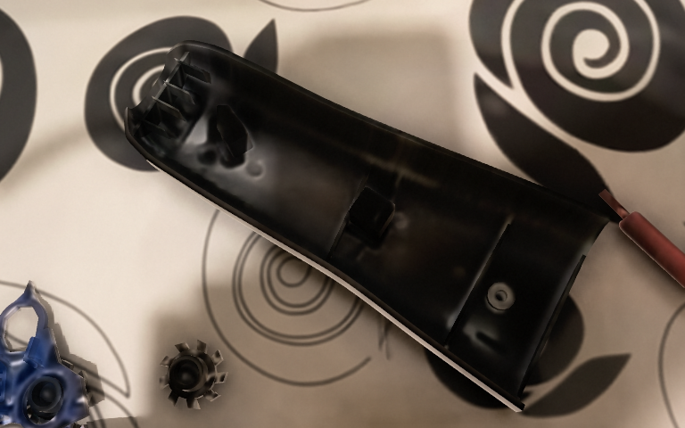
How far away does the black plastic cover at (481, 264) sit from the point where this was shot? Tell me briefly.
=> Somewhere near 193 millimetres.
depth of the small metal gear at (191, 381)
Tell me briefly.
=> Depth: 183 millimetres.
In this image, is point (146, 275) over 300 millimetres away from the camera?
=> no
So how far away from us is point (1, 387) in this picture? Tell me briefly.
=> The depth is 181 millimetres.
how far away is point (25, 390) from the camera in this shot
Tell me briefly.
=> About 182 millimetres from the camera.
how far apart the small metal gear at (191, 381) and the black plastic cover at (481, 264)
Tell me briefly.
=> Just about 84 millimetres.
